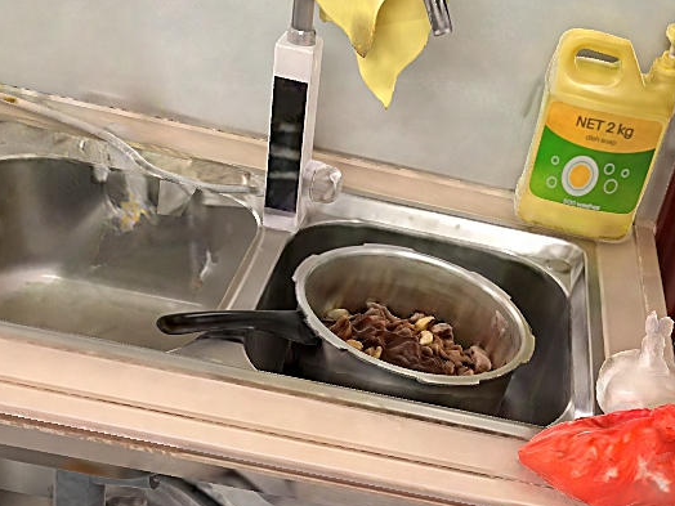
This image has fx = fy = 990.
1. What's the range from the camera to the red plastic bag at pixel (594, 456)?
Its depth is about 762 mm.
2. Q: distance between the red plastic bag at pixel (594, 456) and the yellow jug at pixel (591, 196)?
Best guess: 456 mm.
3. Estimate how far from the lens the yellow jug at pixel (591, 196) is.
Roughly 1143 mm from the viewpoint.
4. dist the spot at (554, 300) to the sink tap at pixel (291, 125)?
The distance is about 363 mm.
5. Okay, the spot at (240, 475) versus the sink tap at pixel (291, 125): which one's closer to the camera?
Going with the spot at (240, 475).
